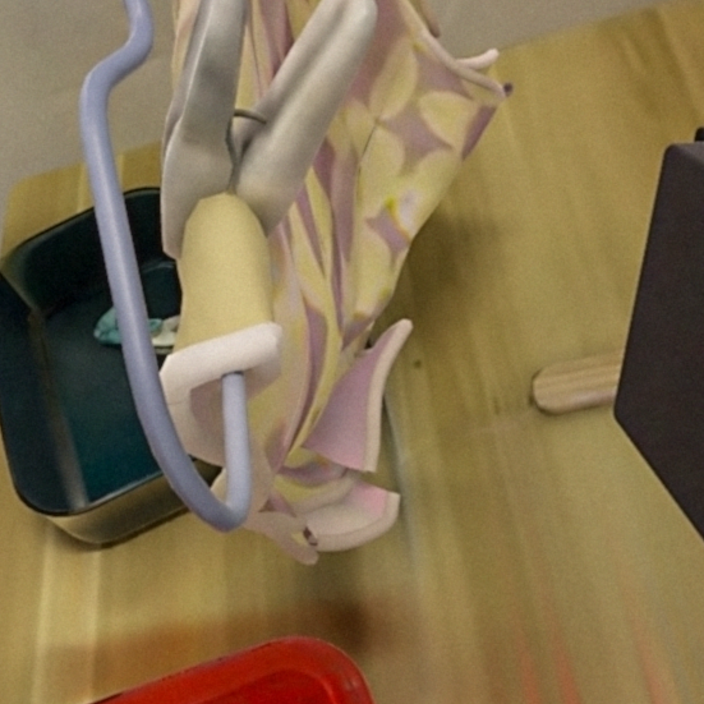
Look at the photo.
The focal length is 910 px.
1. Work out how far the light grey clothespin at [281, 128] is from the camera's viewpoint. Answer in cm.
Close to 14.5cm.
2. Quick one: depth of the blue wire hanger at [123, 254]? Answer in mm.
About 107mm from the camera.
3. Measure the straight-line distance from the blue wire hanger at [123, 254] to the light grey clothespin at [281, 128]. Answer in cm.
The distance is about 4.8cm.
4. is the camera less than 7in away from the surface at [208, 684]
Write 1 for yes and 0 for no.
0
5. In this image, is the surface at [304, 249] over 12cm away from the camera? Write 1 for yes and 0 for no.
1
